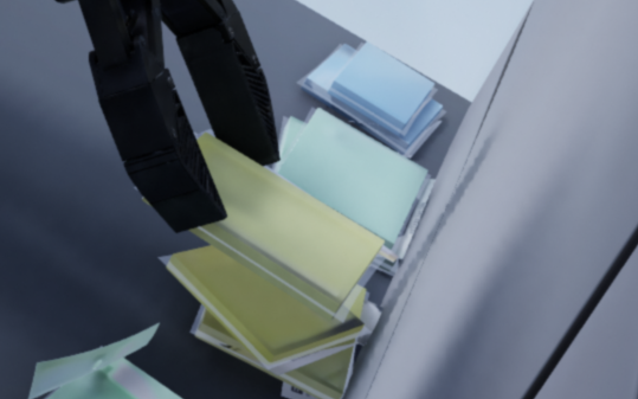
1. Say the depth of the blue note pack at column 398, row 84. Report lengths in feet. Reply in plain English.
Its depth is about 4.3ft.
2. is the spot at pixel column 348, row 128 more distant from the lens than the yellow note pack at column 305, row 238
yes
3. Find the distance between the spot at pixel column 333, row 126 and the camera. Report lengths in feet. Reply in plain English.
I'd estimate 4.0ft.
4. What depth does the camera see the spot at pixel column 412, row 82 at in feet? Reply in plain English.
Depth: 4.4ft.
5. What's the range from the camera to the spot at pixel column 385, row 108 in feet? Reply in plain English.
The depth is 4.2ft.
6. Camera-to-spot at pixel column 244, row 319 range in feet? Reply in plain English.
That's 3.3ft.
7. From the camera, how far is the spot at pixel column 234, row 341 in feet? Reply in plain English.
I'd say 3.3ft.
